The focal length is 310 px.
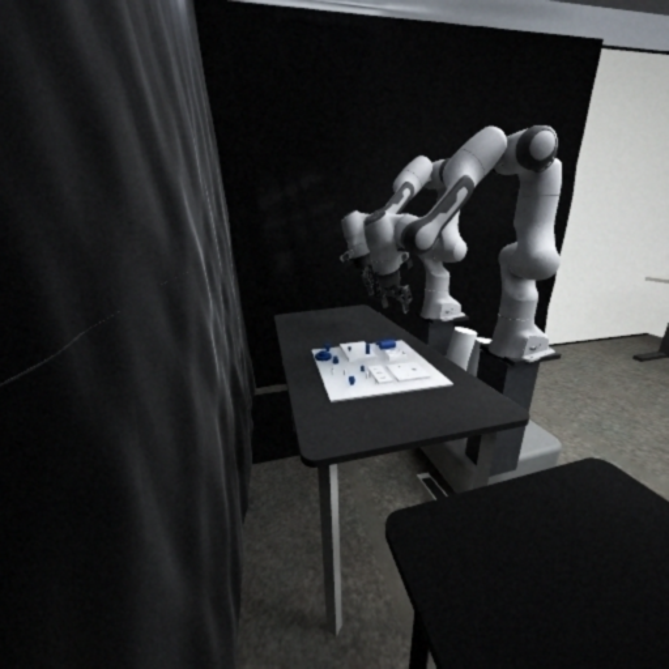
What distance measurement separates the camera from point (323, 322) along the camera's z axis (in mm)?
1583

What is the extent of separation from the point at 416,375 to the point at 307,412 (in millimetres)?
371

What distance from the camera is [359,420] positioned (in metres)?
0.790

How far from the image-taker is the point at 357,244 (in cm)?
129.1

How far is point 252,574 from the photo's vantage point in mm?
1146

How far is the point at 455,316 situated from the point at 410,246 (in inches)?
30.92

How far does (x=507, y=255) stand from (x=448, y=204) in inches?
13.61

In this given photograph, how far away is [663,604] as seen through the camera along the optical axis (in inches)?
16.35

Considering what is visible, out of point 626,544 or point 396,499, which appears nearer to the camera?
point 626,544

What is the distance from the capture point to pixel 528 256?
3.062 feet

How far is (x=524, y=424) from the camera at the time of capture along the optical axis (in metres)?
0.779

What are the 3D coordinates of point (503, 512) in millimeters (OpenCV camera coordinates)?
(303, 319, 551)

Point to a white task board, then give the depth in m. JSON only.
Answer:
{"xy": [420, 375], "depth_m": 0.976}

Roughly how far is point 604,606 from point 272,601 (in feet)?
3.379

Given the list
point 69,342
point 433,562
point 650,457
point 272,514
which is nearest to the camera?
point 69,342

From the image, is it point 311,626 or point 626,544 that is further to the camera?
point 311,626

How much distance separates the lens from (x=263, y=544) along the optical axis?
125.3 cm

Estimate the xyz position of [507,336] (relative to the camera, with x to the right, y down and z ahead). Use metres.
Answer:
(0.608, 0.007, 1.080)
